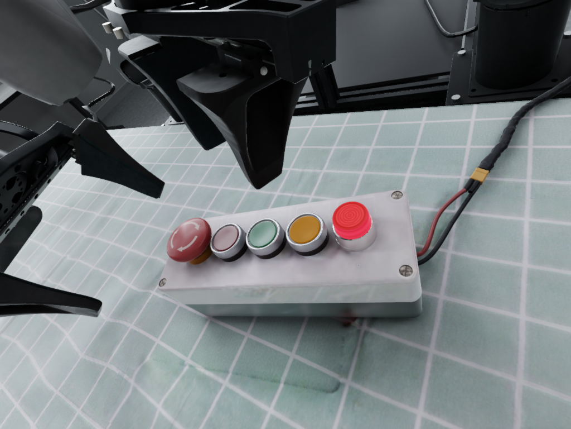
Give me the range from the camera to the cart wires at 449,36. Roughly is fine. Answer: 0.46 m.
Give me the range from the camera to point 63,389. Roughly is fine. Answer: 0.29 m.
Give me the range from the camera to point 214,299. Roughly is fine. Answer: 0.22 m.
Give me the range from the camera to point 385,405. Roughly is fine. Answer: 0.18 m.
